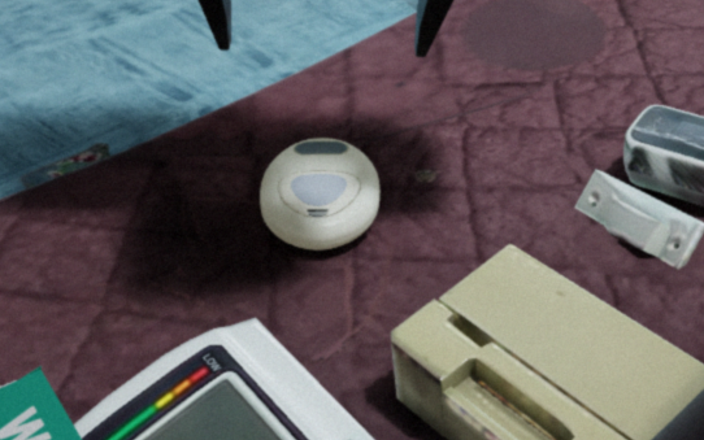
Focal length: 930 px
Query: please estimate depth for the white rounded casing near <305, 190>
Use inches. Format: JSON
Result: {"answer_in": 16.2}
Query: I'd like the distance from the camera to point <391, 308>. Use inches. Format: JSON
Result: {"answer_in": 14.9}
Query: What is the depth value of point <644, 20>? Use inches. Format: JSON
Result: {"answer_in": 21.8}
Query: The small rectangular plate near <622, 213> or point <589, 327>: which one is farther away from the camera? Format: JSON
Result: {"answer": "small rectangular plate near <622, 213>"}
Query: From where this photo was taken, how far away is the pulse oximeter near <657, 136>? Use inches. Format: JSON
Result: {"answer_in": 16.2}
